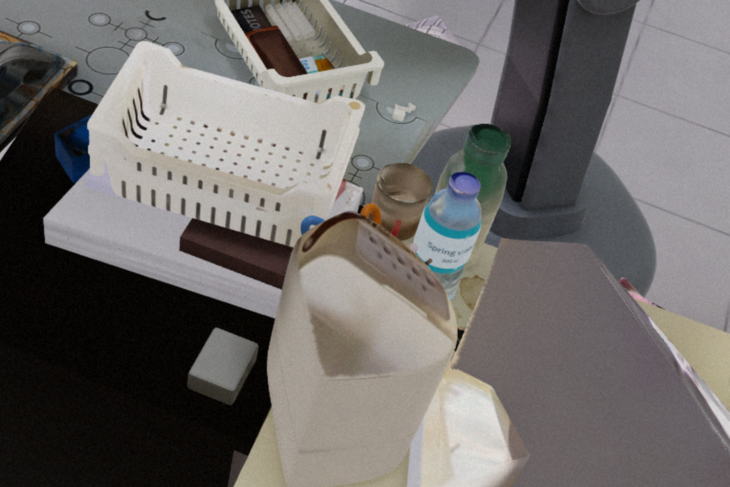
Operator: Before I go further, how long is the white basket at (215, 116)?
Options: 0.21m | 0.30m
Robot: 0.30m
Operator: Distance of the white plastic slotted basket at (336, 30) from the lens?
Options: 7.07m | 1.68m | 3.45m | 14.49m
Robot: 1.68m
